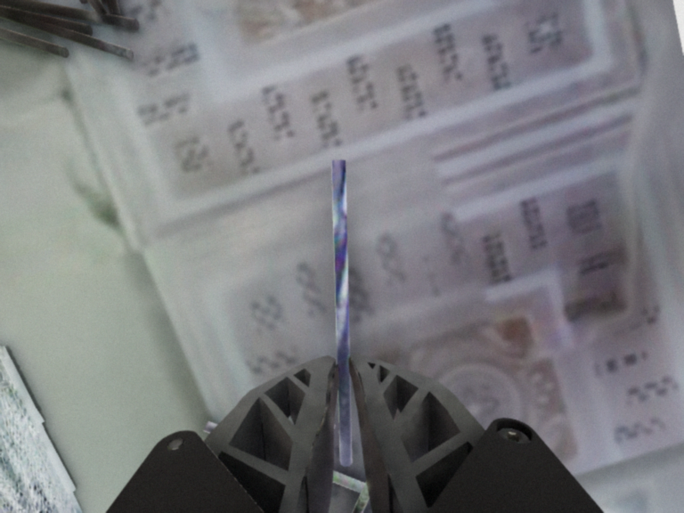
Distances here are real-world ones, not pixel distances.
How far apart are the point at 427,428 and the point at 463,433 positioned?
0.018m

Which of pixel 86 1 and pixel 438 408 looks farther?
pixel 86 1

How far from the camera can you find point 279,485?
57 mm

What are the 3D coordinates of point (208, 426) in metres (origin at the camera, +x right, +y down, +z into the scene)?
(-0.067, 0.085, 0.165)

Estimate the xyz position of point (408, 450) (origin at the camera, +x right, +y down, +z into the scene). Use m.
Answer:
(0.014, 0.041, 0.071)

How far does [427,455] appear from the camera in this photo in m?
0.061

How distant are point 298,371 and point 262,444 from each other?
0.076ft

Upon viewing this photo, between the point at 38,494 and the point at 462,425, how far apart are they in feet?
0.740

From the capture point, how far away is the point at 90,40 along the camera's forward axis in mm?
144

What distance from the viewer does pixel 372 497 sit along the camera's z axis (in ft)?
0.224

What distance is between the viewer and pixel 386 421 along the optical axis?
71 millimetres

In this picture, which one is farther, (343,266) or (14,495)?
(14,495)

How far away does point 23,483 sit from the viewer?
0.170 meters

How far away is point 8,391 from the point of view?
16.3 centimetres

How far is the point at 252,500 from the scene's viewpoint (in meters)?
0.045

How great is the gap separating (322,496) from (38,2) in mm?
216

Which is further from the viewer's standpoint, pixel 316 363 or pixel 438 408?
pixel 316 363
